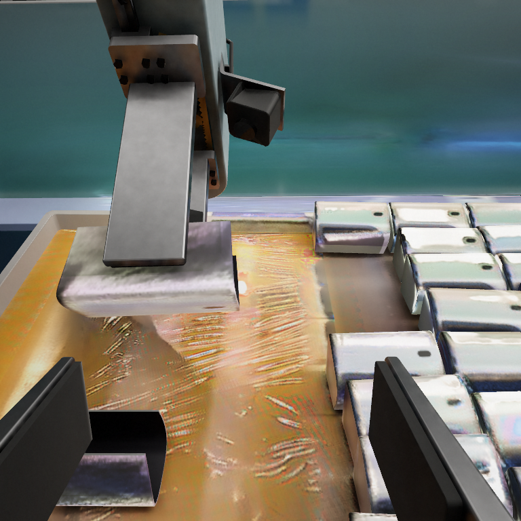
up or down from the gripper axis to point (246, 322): down
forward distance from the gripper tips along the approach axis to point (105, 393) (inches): 4.8
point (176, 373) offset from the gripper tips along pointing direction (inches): 5.4
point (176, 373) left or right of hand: left
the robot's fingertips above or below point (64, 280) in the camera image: below
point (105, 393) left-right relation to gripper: left
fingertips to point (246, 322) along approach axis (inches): 7.0
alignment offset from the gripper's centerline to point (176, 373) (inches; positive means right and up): [-1.9, -3.0]
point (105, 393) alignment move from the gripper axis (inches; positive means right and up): [-3.6, -3.2]
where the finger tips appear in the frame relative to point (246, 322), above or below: below
